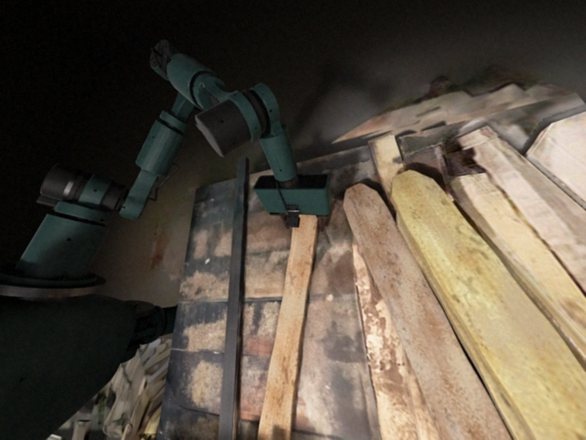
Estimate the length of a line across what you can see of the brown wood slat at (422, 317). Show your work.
True size ≈ 8.5 cm
Opposite edges: (396, 331), (442, 307)
Apparent size = √((442 − 396)² + (331 − 307)²) = 52 px
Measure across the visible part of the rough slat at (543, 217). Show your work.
True size ≈ 13.4 cm
Opposite edges: (504, 254), (568, 196)
Apparent size = √((568 − 504)² + (254 − 196)²) = 86 px
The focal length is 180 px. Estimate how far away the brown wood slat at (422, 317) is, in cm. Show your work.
Distance = focal length × true size / apparent size = 180 × 8.5 / 52 = 29.4 cm
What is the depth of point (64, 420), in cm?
38.8
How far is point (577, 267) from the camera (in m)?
0.249
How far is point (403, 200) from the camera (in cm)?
35.0
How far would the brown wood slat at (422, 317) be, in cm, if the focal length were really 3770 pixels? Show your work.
Distance = focal length × true size / apparent size = 3770 × 8.5 / 52 = 616.2 cm
